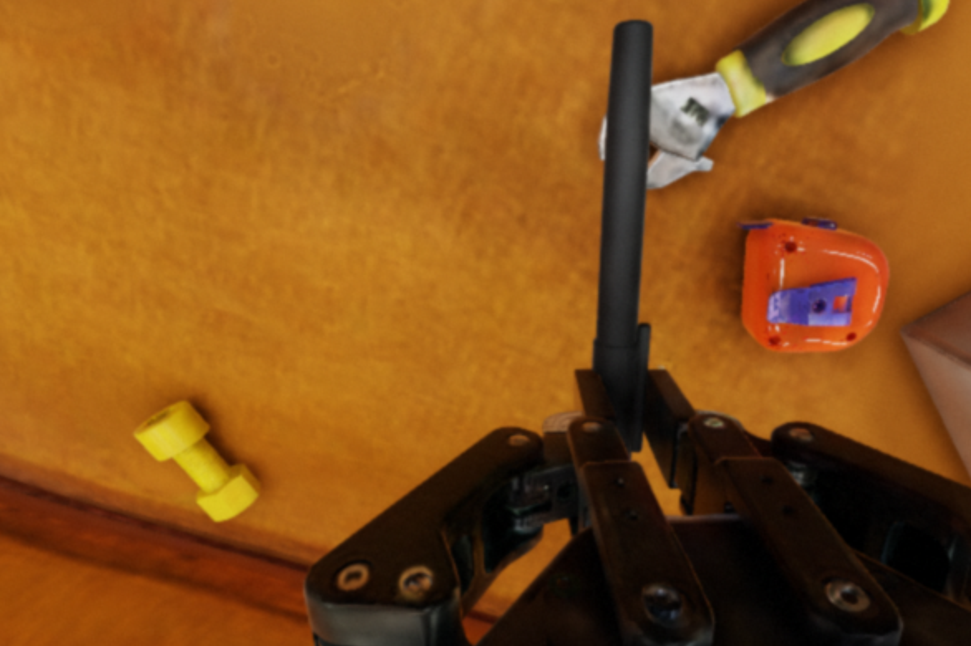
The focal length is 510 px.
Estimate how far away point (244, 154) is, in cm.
23.2
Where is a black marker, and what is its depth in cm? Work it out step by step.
Position in the image: (627, 171)
Edges: (617, 347), (633, 20)
Size in the image = sqrt((633 - 617)^2 + (347 - 20)^2) = 327 px
Real size: about 8.4 cm
Depth = focal length * real size / size in the image = 510 * 8.4 / 327 = 13.1 cm
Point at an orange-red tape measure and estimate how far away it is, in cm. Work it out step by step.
Position in the image: (782, 298)
Edges: (810, 217), (816, 350)
Size in the image = sqrt((816 - 810)^2 + (350 - 217)^2) = 133 px
Real size: about 5.6 cm
Depth = focal length * real size / size in the image = 510 * 5.6 / 133 = 21.5 cm
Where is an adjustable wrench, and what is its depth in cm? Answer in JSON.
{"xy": [784, 70], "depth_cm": 19.5}
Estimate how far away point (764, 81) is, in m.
0.197
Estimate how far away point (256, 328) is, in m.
0.265
